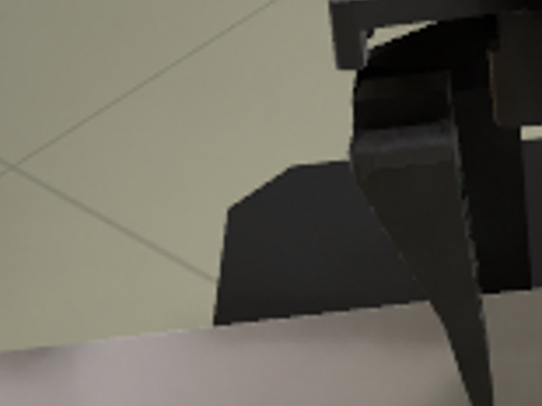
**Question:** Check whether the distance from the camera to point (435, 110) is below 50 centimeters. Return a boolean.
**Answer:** True

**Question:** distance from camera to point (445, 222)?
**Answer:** 27.8 centimeters or so.

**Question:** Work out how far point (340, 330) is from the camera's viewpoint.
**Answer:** 42.5 centimeters or so.

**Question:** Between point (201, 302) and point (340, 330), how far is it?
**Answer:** 127.2 centimeters

